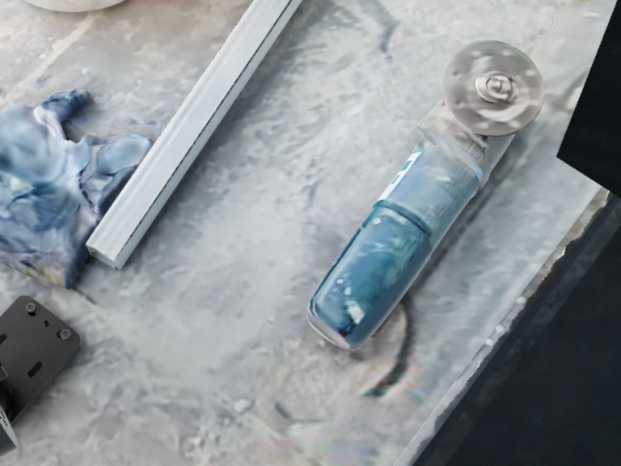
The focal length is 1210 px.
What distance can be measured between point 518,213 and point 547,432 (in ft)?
0.637

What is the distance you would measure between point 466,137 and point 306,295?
0.188m

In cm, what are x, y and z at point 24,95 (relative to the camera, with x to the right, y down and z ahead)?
(-26.1, -12.5, 110.4)

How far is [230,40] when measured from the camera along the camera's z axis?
1.071m

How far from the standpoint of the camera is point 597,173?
51.3 centimetres

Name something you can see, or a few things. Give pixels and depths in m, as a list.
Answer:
- long metal bar (176, 151): 1.037 m
- blue angle grinder (441, 156): 1.004 m

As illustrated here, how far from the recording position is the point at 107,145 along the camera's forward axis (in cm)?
105.6

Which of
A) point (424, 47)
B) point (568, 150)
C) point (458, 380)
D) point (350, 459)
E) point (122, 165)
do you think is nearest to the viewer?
point (568, 150)

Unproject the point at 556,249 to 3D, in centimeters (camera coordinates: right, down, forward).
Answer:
(19.0, 1.3, 93.4)

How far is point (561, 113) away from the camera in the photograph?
1094 mm

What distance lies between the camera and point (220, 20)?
113.7 cm

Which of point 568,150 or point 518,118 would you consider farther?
point 518,118

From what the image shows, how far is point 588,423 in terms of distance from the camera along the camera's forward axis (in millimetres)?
979

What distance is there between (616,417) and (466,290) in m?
0.160

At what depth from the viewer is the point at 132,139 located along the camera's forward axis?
105.6 centimetres

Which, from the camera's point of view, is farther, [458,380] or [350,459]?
[350,459]

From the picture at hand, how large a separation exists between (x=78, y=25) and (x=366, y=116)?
0.286 meters

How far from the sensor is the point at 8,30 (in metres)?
1.133
